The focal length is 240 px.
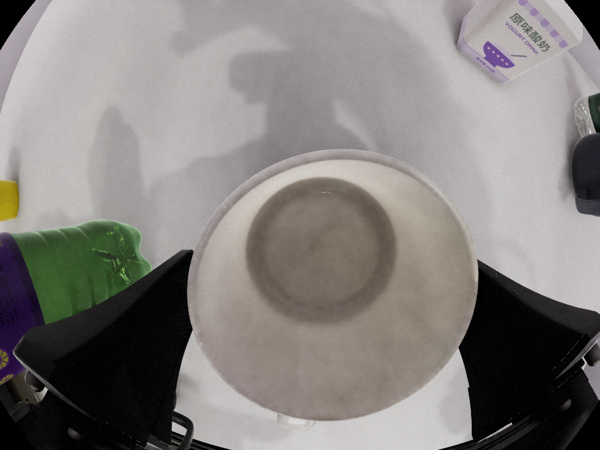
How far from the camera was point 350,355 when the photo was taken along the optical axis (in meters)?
0.096

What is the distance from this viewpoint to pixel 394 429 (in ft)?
0.527

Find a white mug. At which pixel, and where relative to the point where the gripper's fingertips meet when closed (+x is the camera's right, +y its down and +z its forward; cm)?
(334, 336), offset (0.9, 4.2, 2.6)

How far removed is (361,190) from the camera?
5.08 inches

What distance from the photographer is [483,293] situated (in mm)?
61

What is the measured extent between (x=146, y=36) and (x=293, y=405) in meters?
0.268

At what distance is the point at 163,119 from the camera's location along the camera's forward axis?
139 mm

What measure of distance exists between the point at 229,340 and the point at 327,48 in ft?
0.580

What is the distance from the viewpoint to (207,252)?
0.059 m

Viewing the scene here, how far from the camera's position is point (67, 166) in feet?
0.469

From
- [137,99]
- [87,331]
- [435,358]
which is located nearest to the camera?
[87,331]

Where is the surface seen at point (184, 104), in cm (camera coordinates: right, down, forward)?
(-8.0, -8.4, 13.8)

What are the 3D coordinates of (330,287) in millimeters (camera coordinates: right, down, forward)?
(18, 38, 142)

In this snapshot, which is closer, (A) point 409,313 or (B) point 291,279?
(A) point 409,313

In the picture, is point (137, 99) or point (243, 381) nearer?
point (243, 381)

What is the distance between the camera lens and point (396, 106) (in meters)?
0.136

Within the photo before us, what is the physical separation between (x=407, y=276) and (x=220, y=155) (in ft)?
0.421

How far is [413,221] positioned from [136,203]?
0.174 meters
